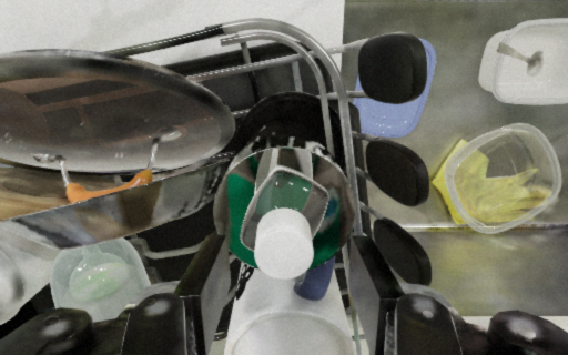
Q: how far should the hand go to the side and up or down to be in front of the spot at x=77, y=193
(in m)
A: Left: 0.116 metres, then up: 0.008 metres.
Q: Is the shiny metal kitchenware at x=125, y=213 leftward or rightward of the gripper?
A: Left.
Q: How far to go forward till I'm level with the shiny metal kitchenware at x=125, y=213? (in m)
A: 0.035 metres.
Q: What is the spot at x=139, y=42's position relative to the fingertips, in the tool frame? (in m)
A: Left: 0.127 metres, then up: 0.104 metres, then forward: 0.184 metres.
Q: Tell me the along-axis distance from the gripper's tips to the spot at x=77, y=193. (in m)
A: 0.058 metres.
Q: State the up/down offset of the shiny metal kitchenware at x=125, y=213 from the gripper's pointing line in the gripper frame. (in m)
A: Up: 0.005 metres.
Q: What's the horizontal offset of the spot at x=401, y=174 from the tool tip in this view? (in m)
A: Right: 0.065 metres.
